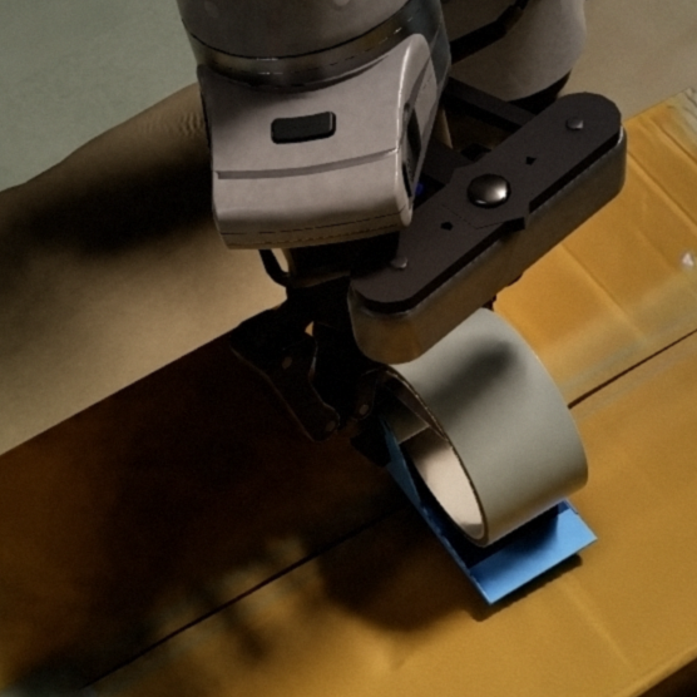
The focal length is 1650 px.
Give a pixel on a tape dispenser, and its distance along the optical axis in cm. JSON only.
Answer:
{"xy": [484, 503], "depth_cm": 64.3}

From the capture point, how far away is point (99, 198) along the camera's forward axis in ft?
4.020

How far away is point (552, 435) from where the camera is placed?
0.645 metres

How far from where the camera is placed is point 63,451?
2.473ft

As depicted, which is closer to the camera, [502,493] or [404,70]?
[404,70]

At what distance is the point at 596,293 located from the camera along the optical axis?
789 millimetres

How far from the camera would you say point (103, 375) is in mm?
1128

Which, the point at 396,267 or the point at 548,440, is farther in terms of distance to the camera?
the point at 548,440

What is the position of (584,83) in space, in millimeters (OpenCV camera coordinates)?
(179, -201, 1251)

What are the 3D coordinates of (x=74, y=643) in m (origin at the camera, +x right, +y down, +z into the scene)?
(-0.117, 0.126, 0.698)

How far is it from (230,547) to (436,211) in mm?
229

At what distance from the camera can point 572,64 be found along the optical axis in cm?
120.4

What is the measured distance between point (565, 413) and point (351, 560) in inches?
4.96

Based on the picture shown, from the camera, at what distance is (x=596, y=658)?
0.672m

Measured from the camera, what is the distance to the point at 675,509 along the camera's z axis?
713mm

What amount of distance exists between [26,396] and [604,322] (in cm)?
48.6

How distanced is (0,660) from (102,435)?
11.6cm
